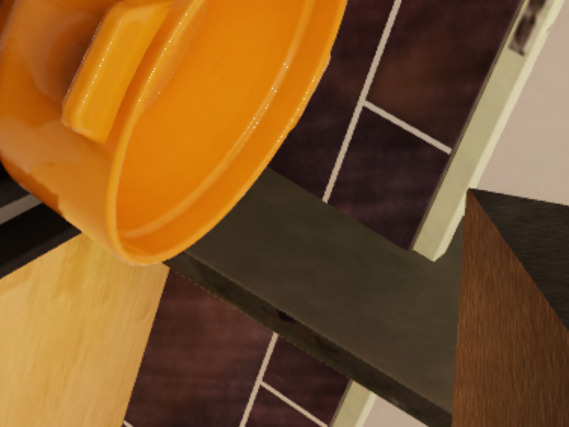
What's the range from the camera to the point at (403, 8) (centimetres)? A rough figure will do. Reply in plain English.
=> The point at (403, 8) lies at roughly 39 cm from the camera.
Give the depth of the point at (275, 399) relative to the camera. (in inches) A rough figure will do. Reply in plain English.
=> Relative to the camera, the point at (275, 399) sits at a depth of 19 in.
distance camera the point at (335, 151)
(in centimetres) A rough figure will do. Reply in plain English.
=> The z-distance from the camera to the point at (335, 151) is 43 cm.
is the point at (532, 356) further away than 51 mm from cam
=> yes
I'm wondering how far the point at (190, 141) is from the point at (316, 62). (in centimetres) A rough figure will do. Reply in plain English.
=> Taking depth into account, the point at (316, 62) and the point at (190, 141) are 4 cm apart.
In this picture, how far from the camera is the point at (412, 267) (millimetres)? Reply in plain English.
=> The z-distance from the camera to the point at (412, 267) is 418 mm.
